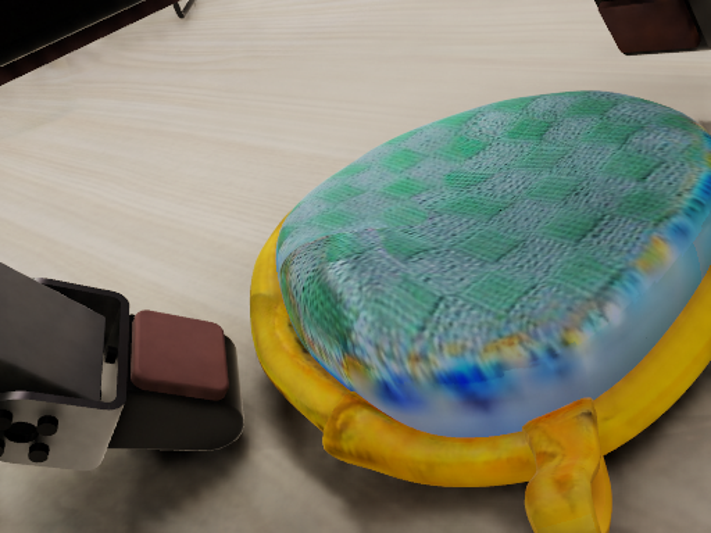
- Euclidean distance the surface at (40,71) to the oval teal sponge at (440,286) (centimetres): 48.8
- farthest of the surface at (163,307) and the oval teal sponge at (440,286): surface at (163,307)
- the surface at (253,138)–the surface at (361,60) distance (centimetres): 7.5
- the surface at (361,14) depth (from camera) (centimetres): 43.6
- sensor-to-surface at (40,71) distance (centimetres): 55.6
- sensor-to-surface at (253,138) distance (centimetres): 33.0
